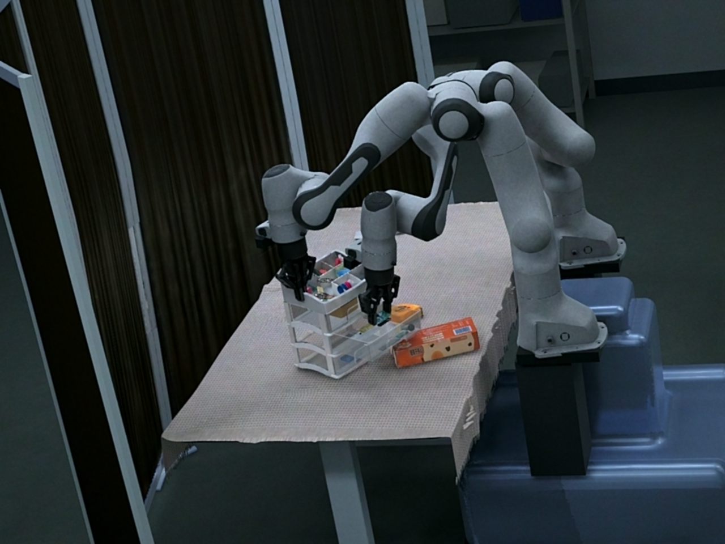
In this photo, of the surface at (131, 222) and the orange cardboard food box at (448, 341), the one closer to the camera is the orange cardboard food box at (448, 341).
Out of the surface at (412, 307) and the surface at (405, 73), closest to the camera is the surface at (412, 307).
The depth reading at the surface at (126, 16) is 4.7 m.
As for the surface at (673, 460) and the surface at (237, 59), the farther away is the surface at (237, 59).
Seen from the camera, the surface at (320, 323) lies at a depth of 4.1 m.
